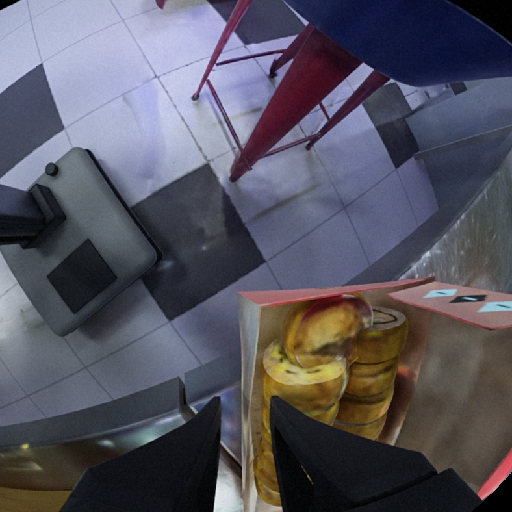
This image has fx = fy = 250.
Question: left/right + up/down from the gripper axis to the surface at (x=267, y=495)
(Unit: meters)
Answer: right 0.017 m; down 0.098 m

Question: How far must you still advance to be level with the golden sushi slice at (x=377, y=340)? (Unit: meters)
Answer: 0.011 m

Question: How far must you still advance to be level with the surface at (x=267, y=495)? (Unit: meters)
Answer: 0.009 m

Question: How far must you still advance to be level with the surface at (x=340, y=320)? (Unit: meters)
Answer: 0.018 m

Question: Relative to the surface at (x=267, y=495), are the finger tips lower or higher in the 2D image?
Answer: higher

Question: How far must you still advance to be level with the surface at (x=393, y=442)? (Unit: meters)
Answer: 0.015 m

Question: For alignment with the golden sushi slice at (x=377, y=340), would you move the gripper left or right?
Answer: right

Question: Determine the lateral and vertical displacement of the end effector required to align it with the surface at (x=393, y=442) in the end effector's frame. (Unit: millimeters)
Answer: right 105 mm; down 69 mm

